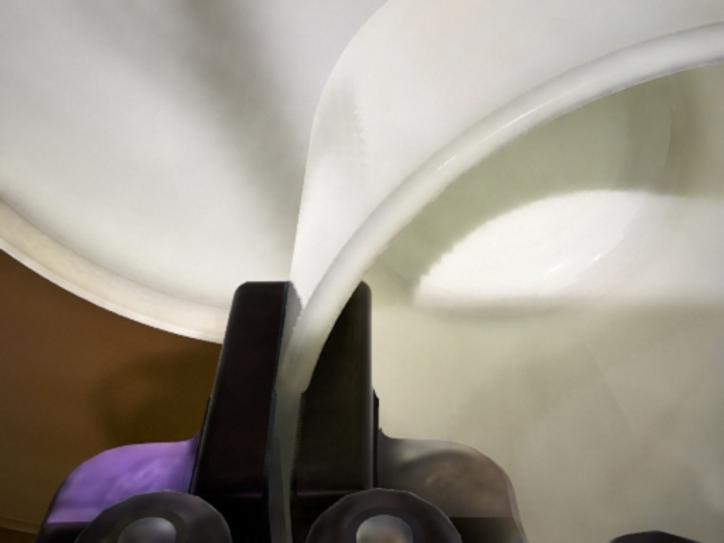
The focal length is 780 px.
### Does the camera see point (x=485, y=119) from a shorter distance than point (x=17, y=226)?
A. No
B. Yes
B

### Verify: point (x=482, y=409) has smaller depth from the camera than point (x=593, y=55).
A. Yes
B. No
B

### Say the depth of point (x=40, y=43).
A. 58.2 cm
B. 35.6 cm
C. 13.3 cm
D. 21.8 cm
D

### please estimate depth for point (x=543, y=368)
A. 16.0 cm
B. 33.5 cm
A

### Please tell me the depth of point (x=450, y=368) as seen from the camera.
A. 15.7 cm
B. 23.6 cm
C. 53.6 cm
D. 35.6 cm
A

